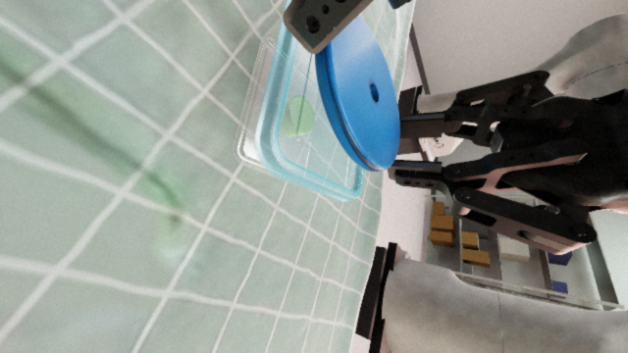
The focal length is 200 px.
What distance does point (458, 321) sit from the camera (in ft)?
0.892

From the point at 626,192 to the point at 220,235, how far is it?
23.0cm

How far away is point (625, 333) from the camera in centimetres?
21.1

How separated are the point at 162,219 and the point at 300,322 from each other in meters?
0.159

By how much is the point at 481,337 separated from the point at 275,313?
0.878ft

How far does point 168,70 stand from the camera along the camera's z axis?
122mm

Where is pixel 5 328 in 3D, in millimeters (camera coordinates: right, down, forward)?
(-117, 58, 77)

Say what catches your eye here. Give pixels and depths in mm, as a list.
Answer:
- blue round disc (361, 81): 126 mm
- clear plastic container (244, 127): 139 mm

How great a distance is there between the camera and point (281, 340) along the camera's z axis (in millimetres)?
177

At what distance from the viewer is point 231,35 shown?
0.506 feet

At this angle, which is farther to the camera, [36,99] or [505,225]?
[505,225]

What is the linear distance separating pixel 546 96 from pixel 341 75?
0.534 feet

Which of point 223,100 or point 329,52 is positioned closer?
point 329,52

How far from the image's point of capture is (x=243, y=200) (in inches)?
6.18

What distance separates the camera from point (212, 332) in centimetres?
13.5

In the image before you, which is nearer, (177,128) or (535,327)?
(177,128)

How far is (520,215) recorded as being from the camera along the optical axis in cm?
11.3

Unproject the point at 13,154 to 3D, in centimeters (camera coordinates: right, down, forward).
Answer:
(-11.8, -0.9, 8.0)
